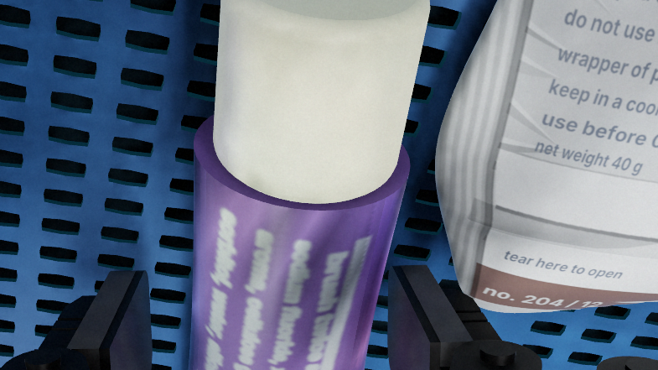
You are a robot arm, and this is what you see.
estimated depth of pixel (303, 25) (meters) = 0.105
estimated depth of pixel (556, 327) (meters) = 0.192
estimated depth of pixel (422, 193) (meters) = 0.166
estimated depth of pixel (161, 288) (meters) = 0.171
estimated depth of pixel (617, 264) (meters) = 0.151
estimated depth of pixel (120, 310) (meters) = 0.134
